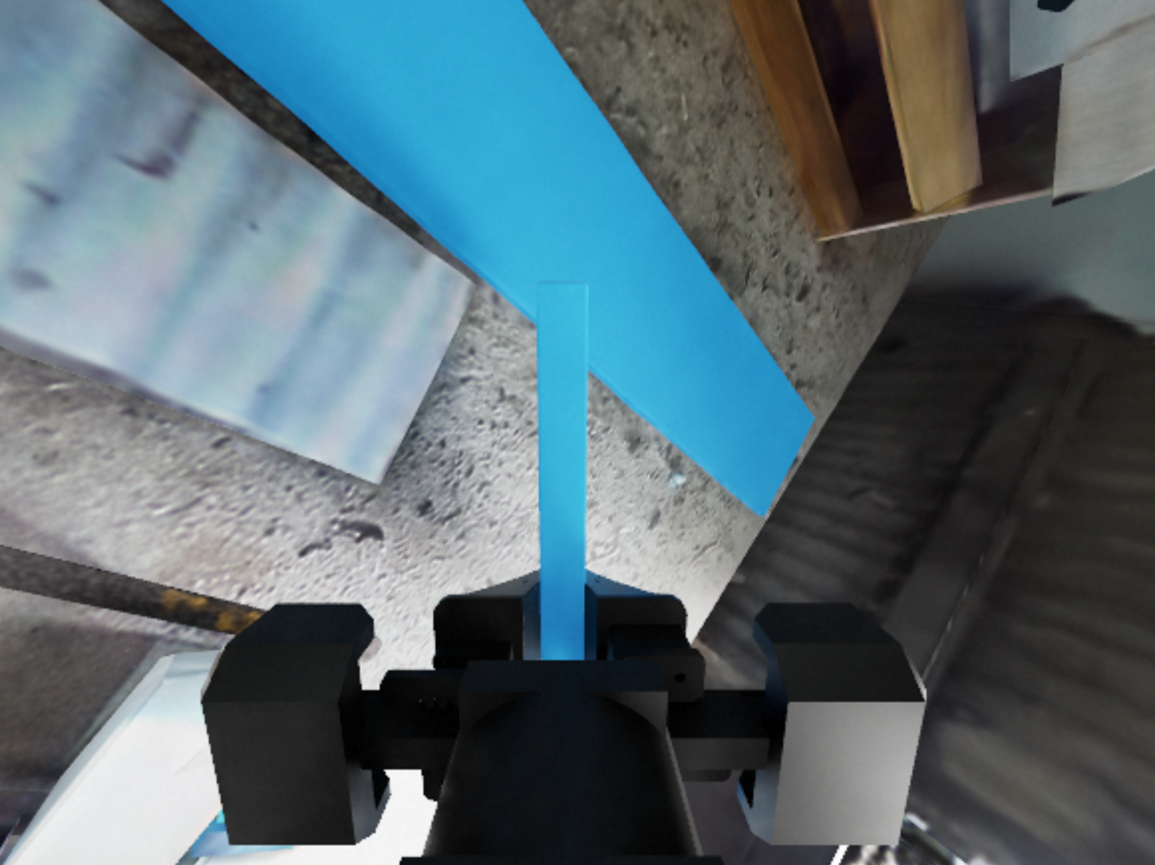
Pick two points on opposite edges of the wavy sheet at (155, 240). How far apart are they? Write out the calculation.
Actual size ≈ 18.3 cm
Edge pixels: (59, 368), (249, 119)
Apparent size = sqrt((249 - 59)^2 + (368 - 119)^2) = 313 px
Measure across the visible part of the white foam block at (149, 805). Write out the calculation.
Actual size ≈ 9.1 cm
Edge pixels: (83, 750), (192, 841)
Apparent size = sqrt((192 - 83)^2 + (841 - 750)^2) = 142 px
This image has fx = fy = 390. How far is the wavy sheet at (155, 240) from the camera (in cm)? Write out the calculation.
Depth = focal length * actual size / apparent size = 390 * 18.3 / 313 = 22.8 cm
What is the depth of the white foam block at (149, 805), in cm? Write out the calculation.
Depth = focal length * actual size / apparent size = 390 * 9.1 / 142 = 25.0 cm
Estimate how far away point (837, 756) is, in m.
0.098
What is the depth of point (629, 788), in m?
0.071
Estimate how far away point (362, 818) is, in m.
0.106
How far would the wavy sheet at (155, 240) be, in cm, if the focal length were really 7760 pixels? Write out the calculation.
Depth = focal length * actual size / apparent size = 7760 * 18.3 / 313 = 453.7 cm
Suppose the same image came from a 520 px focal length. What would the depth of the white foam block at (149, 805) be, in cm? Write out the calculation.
Depth = focal length * actual size / apparent size = 520 * 9.1 / 142 = 33.3 cm
